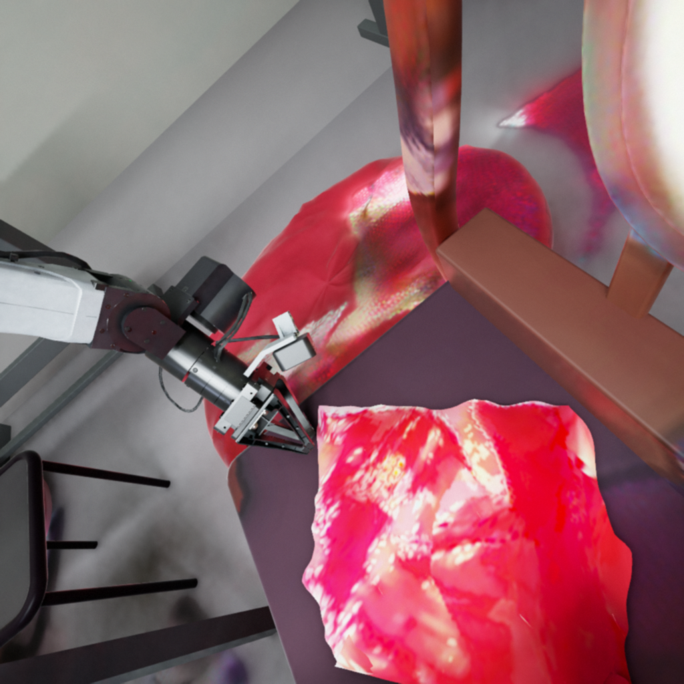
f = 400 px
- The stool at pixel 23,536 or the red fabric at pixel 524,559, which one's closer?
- The red fabric.
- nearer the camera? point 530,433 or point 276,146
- Point 530,433.
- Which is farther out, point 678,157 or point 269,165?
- Point 269,165.
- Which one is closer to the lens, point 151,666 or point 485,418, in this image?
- Point 485,418.
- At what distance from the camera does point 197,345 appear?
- 0.418 m.
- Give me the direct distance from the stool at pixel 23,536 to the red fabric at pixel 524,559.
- 0.871 m.
